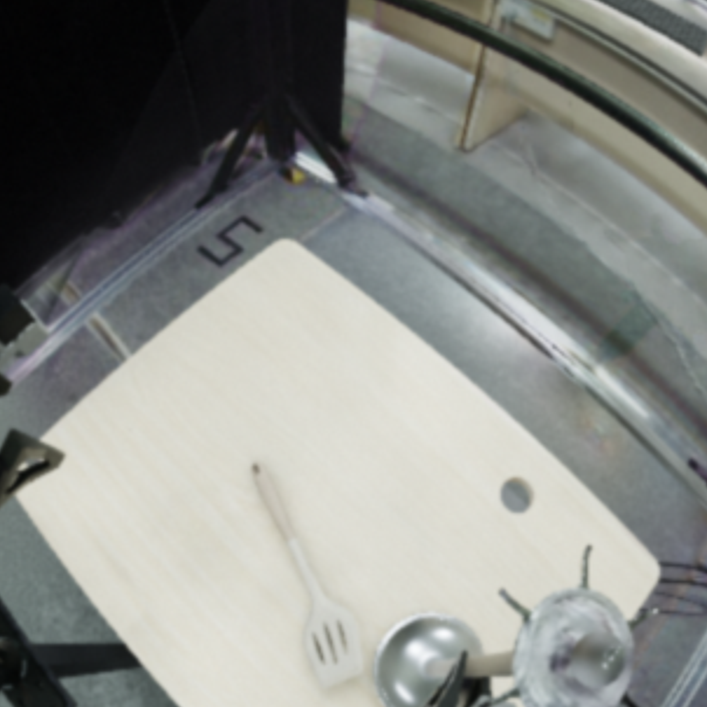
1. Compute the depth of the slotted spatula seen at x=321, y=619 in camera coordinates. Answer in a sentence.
It's about 0.605 m away.
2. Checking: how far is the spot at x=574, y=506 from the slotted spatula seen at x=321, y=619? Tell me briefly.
Close to 0.388 m.
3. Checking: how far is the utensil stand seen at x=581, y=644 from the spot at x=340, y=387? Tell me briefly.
Roughly 0.563 m.
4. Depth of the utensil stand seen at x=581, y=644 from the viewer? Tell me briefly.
Looks like 0.248 m.
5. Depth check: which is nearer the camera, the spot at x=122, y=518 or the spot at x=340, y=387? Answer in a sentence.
That's the spot at x=122, y=518.
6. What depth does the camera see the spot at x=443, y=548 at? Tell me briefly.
0.676 m.
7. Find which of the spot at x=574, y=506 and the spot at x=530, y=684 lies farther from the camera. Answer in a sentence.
My answer is the spot at x=574, y=506.
